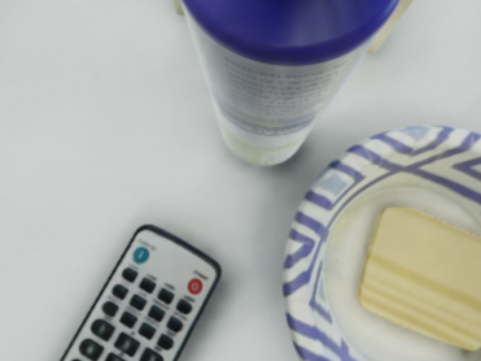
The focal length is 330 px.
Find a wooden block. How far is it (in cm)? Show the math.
Position in the image: (458, 273)
Edges: (414, 331), (454, 226)
Size in pixels = sqrt((454 - 414)**2 + (331 - 226)**2) = 112 px
Physical size ~ 5.8 cm
Depth = focal length * physical size / size in pixels = 330 * 5.8 / 112 = 17.1 cm
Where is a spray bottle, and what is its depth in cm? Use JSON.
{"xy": [263, 109], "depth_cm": 9.6}
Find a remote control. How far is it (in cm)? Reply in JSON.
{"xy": [131, 344], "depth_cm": 15.6}
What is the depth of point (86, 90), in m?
0.206
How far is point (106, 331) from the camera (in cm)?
15.7
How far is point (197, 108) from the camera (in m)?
0.204
